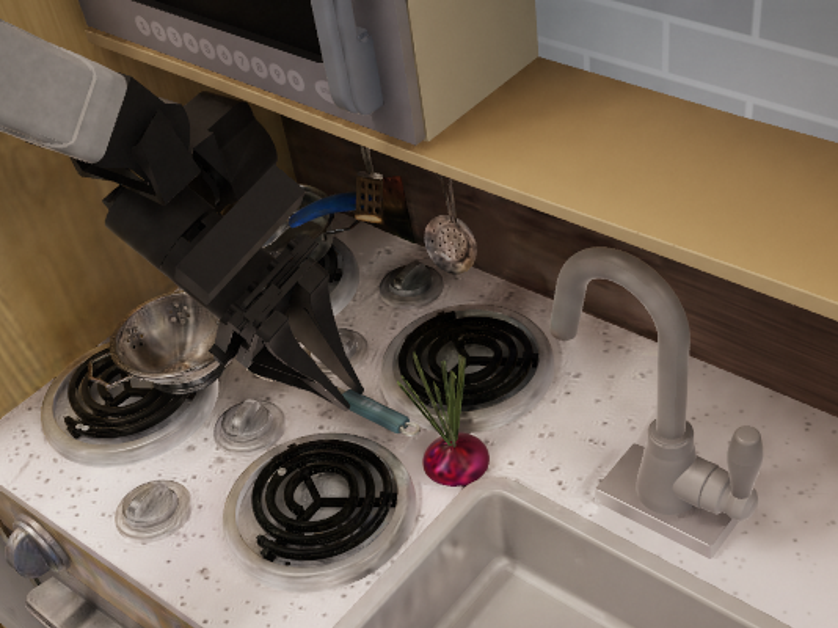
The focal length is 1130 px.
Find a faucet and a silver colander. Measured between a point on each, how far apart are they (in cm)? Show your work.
Faucet: at (674, 368), depth ~ 67.1 cm
Silver colander: at (174, 350), depth ~ 88.8 cm
Difference in the image plane ~ 35.8 cm
Depth difference = 88.8 - 67.1 = 21.7 cm
Straight-line distance = sqrt(difference in the image plane**2 + depth difference**2) = sqrt(35.8**2 + 21.7**2) = 41.9 cm
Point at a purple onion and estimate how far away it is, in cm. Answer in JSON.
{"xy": [448, 467], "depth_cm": 79.5}
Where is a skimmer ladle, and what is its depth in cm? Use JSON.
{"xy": [454, 220], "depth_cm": 86.1}
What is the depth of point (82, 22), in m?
0.814
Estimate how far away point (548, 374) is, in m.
0.860
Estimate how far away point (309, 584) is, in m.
0.741
